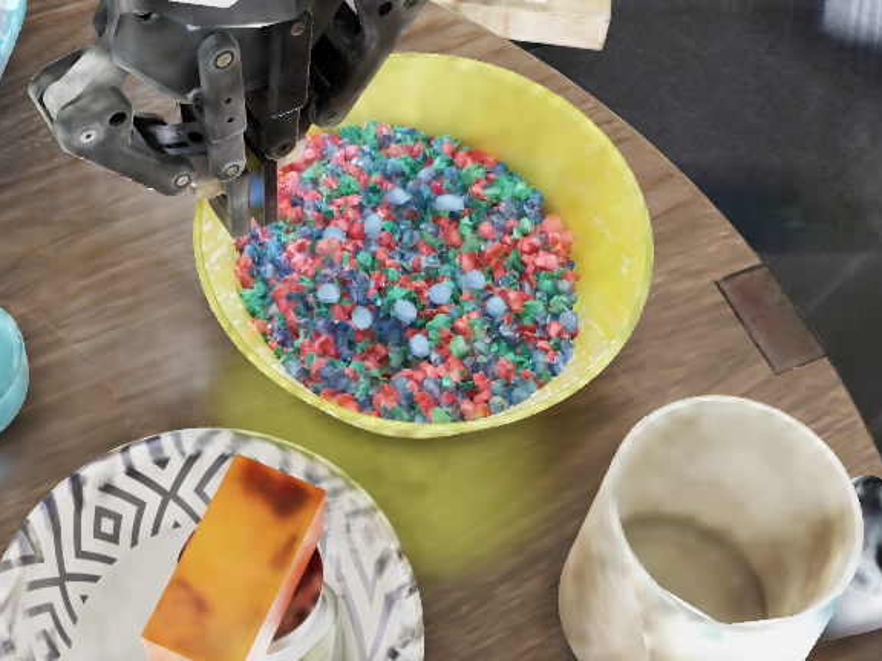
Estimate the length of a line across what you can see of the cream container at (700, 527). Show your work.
Actual span ≈ 8.7 cm
Edges: (581, 527), (863, 527)
Span in pixels = 863 - 581 = 282 px
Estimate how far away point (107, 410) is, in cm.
54.6
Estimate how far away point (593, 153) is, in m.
0.54
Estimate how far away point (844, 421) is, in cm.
54.8
